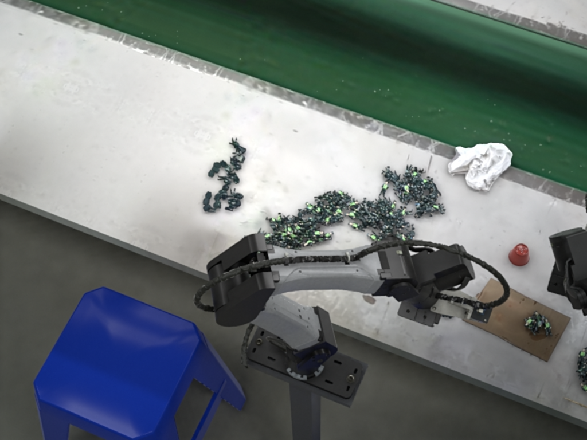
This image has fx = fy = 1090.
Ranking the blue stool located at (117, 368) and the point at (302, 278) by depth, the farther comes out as the blue stool located at (117, 368).
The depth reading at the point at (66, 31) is 2.30 m.
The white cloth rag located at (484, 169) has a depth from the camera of 2.09 m.
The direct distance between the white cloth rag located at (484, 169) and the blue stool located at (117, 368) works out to 0.84 m.
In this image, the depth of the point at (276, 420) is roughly 2.64 m.
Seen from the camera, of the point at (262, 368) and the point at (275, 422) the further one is the point at (275, 422).
